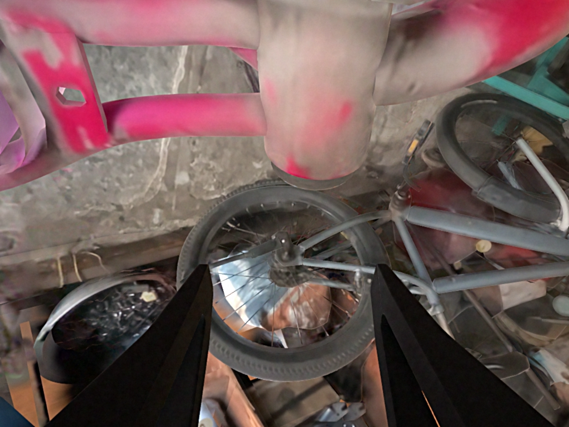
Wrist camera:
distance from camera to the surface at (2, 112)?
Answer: 12.0 centimetres.
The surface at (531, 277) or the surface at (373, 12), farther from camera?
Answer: The surface at (531, 277).
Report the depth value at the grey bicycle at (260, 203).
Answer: 100.5 centimetres.
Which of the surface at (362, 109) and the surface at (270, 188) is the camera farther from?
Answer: The surface at (270, 188).
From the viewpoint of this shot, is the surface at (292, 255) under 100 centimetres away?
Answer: Yes.
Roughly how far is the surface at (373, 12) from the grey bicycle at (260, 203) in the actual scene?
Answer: 90.8 centimetres.
